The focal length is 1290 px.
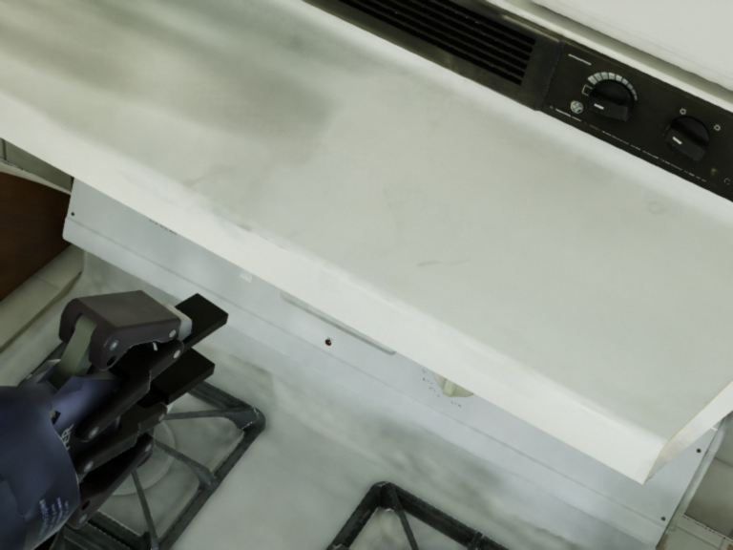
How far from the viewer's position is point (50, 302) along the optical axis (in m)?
1.567

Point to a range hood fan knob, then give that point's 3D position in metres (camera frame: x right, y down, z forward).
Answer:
(617, 103), at (0.149, -0.102, 0.764)

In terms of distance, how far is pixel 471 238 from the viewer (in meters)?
0.777

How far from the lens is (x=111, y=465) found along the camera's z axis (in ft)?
2.104

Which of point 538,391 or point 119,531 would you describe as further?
point 119,531

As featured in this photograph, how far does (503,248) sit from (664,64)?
0.144 m

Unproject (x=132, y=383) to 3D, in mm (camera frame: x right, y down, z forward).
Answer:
(-108, 50, 594)

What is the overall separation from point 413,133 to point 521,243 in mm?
102

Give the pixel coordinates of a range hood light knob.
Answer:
(692, 139)

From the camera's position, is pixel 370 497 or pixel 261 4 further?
pixel 370 497

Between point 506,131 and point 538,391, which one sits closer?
point 538,391

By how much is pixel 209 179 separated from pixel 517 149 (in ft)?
0.634

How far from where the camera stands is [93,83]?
0.837 metres

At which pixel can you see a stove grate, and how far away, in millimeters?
[255, 427], 1475 millimeters

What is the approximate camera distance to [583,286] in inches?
29.94

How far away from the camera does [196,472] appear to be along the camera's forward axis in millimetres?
1410

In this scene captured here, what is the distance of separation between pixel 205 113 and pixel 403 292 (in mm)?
180

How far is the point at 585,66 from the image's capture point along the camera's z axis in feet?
2.533

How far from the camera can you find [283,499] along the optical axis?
1.418 metres

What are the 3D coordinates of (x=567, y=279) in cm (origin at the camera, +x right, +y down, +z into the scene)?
(11.9, 0.3, 76.3)
